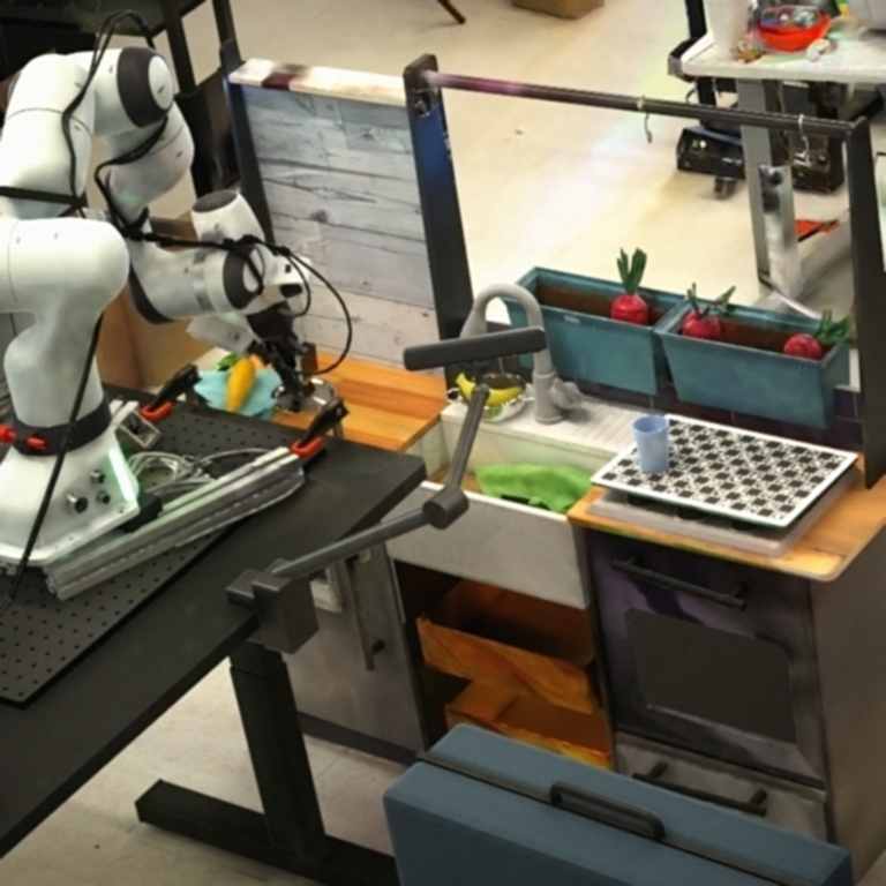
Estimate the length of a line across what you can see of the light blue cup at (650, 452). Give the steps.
Real size ~ 7.9 cm
Endpoints: (650, 415), (650, 474)
Size in pixels = 474 - 415 = 59 px
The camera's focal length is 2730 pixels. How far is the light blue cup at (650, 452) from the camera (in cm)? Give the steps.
Distance = focal length * real size / size in pixels = 2730 * 7.9 / 59 = 365.5 cm
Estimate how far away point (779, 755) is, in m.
3.715
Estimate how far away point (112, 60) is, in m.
3.470
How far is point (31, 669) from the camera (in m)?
3.266
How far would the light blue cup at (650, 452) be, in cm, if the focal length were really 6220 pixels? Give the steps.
Distance = focal length * real size / size in pixels = 6220 * 7.9 / 59 = 832.8 cm
